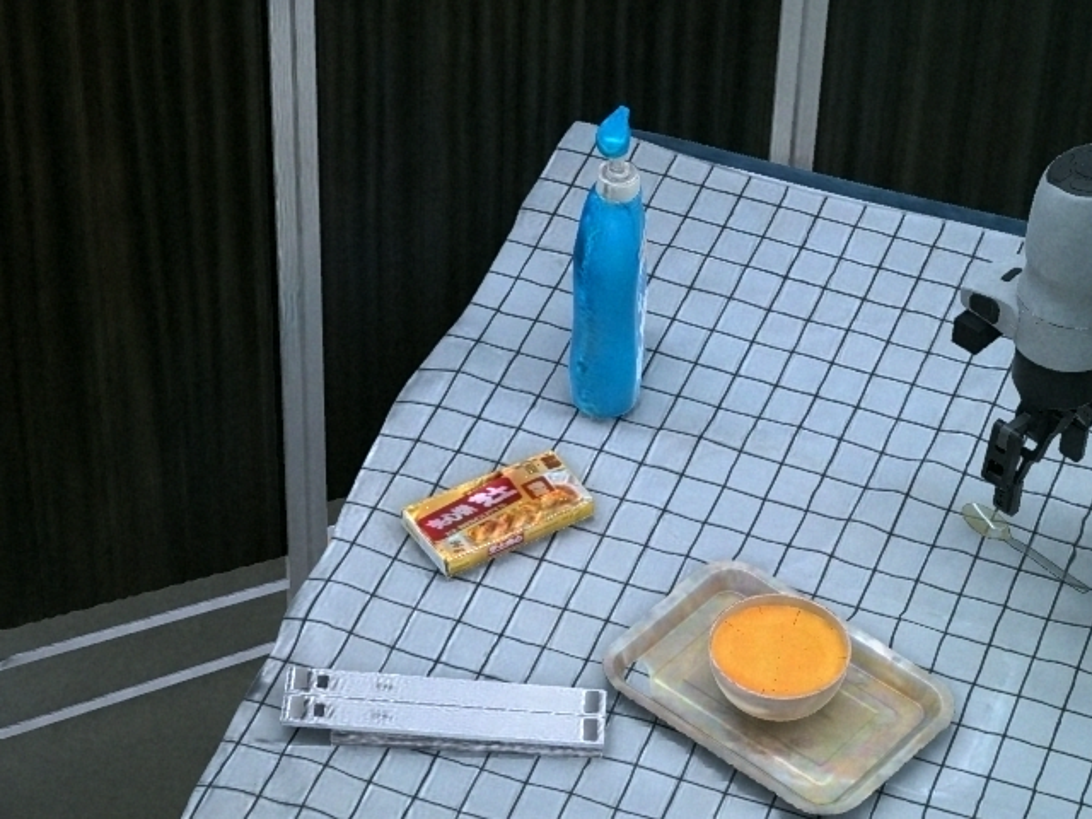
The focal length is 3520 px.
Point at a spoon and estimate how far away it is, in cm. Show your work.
Location: (971, 514)
Edge pixels: (963, 506), (1088, 589)
Size in the image = sqrt((1088 - 963)^2 + (589 - 506)^2) = 150 px
Physical size: about 13.3 cm
Distance = focal length * physical size / size in the image = 3520 * 13.3 / 150 = 312.1 cm
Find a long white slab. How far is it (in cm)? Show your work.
Location: (577, 720)
Edge pixels: (283, 703), (603, 727)
Size in the image = sqrt((603 - 283)^2 + (727 - 703)^2) = 321 px
Physical size: about 25.7 cm
Distance = focal length * physical size / size in the image = 3520 * 25.7 / 321 = 281.8 cm
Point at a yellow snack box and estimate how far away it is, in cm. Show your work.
Location: (444, 526)
Edge pixels: (419, 545), (576, 477)
Size in the image = sqrt((576 - 419)^2 + (545 - 477)^2) = 171 px
Physical size: about 15.2 cm
Distance = focal length * physical size / size in the image = 3520 * 15.2 / 171 = 312.9 cm
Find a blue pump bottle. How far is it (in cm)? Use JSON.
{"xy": [598, 347], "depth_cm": 305.8}
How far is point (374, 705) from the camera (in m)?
2.820
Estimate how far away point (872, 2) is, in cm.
357.7
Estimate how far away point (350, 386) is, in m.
3.665
